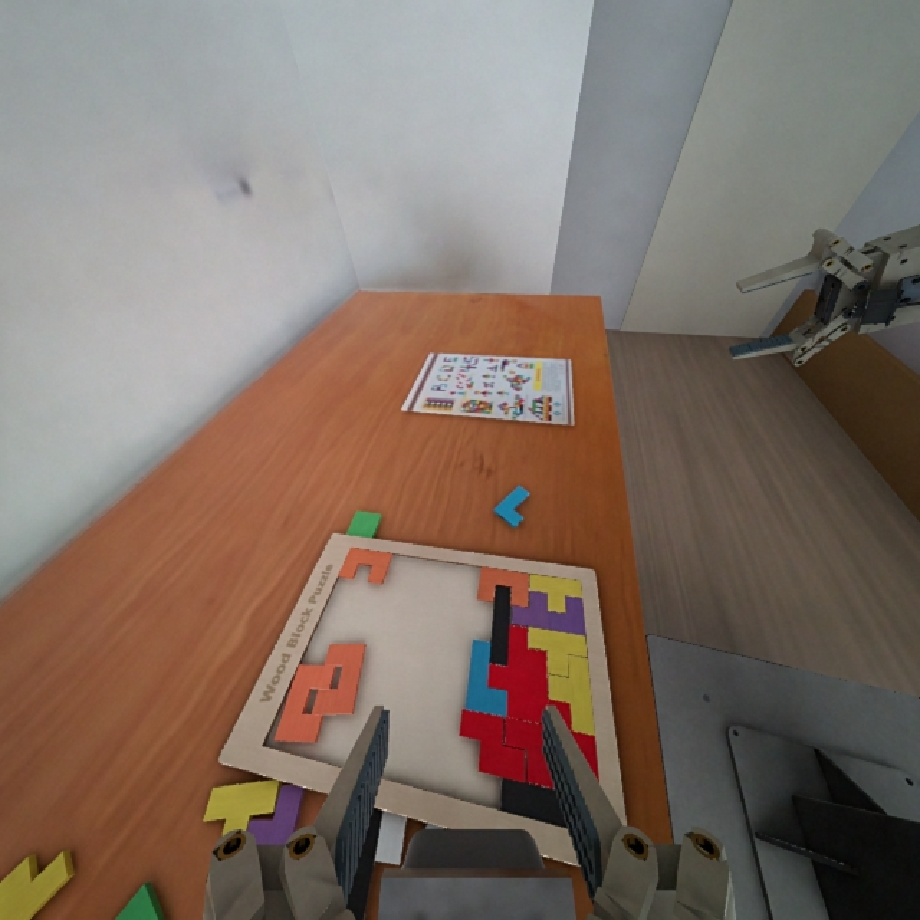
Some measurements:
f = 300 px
### how far left-right is the red block at x=539, y=689 relative to the hand
a. left 57 mm
b. right 57 mm
b

### the light wooden puzzle tray at x=397, y=626 less than 90 mm from the end effector fingertips
a. Yes
b. No
b

### How far forward, along the gripper's axis, is the picture instruction sheet at x=516, y=380 from the tips of the jaws?
a. 312 mm
b. 222 mm
c. 113 mm
d. 158 mm
a

### Which way and how far, on each of its three axes, should the hand travel to reach the white block at x=388, y=827?
a. left 46 mm, then down 97 mm, then forward 51 mm
b. right 46 mm, then up 97 mm, then forward 51 mm
c. left 46 mm, then up 97 mm, then forward 51 mm
d. right 46 mm, then down 97 mm, then forward 51 mm
a

### Determine the axial distance between the fingertips and the point at x=453, y=486.
a. 443 mm
b. 92 mm
c. 42 mm
d. 202 mm
d

### My fingers need to get to the purple block at x=572, y=608. Left or right, up or down, forward or back, by how much each?
a. left 94 mm, then up 11 mm, then forward 110 mm
b. right 94 mm, then up 11 mm, then forward 110 mm
b

### how far left or right do the fingers have to go to be in line with the picture instruction sheet at x=516, y=380
a. left 90 mm
b. right 90 mm
b

